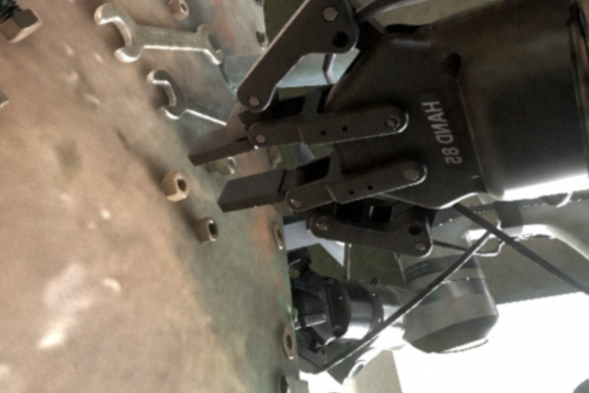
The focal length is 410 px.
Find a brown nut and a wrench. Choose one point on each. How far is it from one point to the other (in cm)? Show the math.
Brown nut: pixel (179, 183), depth ≈ 24.0 cm
Wrench: pixel (201, 41), depth ≈ 33.3 cm
Offset across the image ≈ 11.1 cm
Depth offset = 33.3 − 24.0 = 9.3 cm
Distance = √(offset across the image² + depth offset²) = √(11.1² + 9.3²) = 14.5 cm
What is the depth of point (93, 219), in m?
0.179
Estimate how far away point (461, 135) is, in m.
0.159
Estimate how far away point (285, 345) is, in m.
0.311
